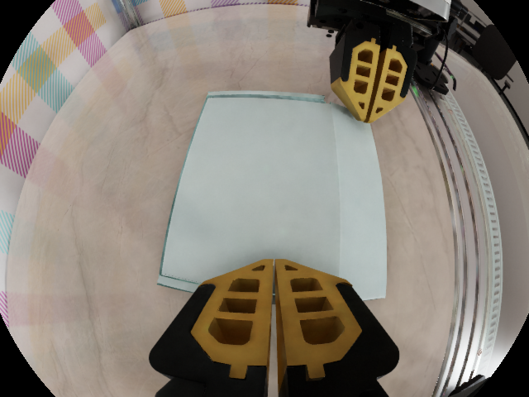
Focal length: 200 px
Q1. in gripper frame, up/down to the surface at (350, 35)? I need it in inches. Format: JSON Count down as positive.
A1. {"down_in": -4.9}

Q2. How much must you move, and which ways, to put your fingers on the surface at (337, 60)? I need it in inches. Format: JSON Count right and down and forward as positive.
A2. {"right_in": 1.9, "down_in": -4.4, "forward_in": 3.3}

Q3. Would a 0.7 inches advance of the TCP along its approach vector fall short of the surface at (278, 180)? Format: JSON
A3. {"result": true}

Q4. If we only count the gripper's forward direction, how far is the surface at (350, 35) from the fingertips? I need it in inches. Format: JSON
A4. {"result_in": 2.4}

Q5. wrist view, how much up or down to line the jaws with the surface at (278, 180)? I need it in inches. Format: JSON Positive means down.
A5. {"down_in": -1.1}

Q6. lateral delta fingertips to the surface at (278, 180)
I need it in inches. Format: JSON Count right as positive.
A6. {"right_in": 0.1}

